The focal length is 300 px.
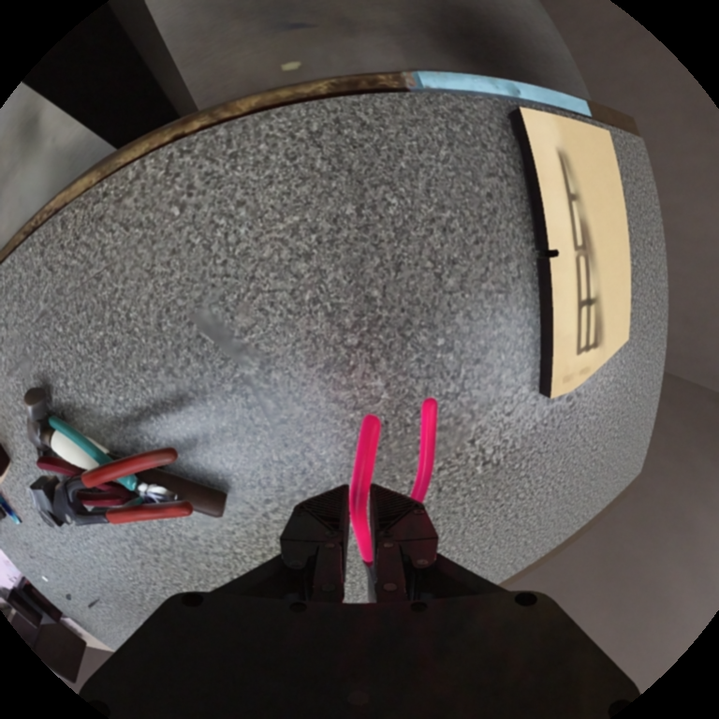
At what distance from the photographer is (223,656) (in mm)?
28

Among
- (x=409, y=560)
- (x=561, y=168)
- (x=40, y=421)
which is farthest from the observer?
(x=561, y=168)

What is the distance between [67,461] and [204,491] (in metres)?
0.151

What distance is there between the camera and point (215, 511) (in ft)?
0.727

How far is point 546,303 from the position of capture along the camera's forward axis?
10.43 inches

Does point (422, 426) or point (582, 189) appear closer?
point (422, 426)

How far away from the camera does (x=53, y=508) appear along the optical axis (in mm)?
167

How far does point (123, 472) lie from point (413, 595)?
8.88 inches

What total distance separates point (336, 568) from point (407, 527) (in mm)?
40

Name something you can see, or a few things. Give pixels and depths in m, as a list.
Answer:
- cream rectangular panel (581, 247): 0.249 m
- pink handled long nose pliers (367, 443): 0.152 m

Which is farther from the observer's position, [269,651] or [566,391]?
[566,391]

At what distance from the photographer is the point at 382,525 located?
114 millimetres

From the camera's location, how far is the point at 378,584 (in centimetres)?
7.0

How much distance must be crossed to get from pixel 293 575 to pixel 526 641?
0.074m

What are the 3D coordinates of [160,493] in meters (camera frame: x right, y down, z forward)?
(-0.161, 0.109, 0.190)

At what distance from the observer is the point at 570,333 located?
271 millimetres

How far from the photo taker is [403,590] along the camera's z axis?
2.63 inches

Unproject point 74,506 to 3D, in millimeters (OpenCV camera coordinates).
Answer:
(-284, 147, 178)
